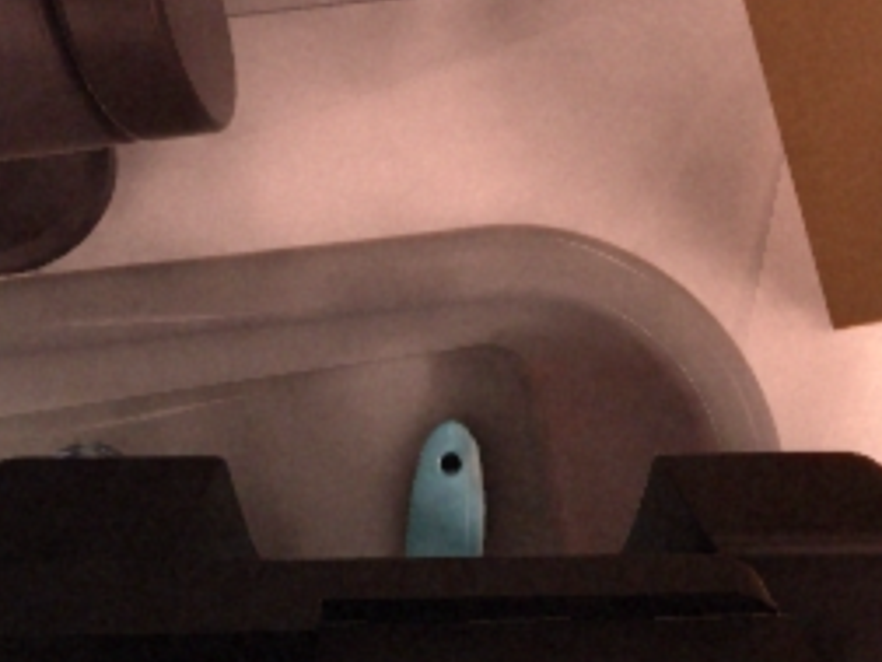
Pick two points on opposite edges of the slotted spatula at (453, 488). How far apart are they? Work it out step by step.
True size ≈ 1.7 cm
Edges: (413, 488), (483, 488)
Size in the image = 483 - 413 = 70 px
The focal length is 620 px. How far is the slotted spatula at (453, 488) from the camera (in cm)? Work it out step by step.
Depth = focal length * true size / size in the image = 620 * 1.7 / 70 = 15.1 cm
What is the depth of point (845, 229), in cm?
10.3
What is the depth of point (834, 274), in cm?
10.8
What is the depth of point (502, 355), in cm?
16.9
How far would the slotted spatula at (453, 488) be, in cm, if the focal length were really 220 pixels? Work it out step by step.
Depth = focal length * true size / size in the image = 220 * 1.7 / 70 = 5.3 cm
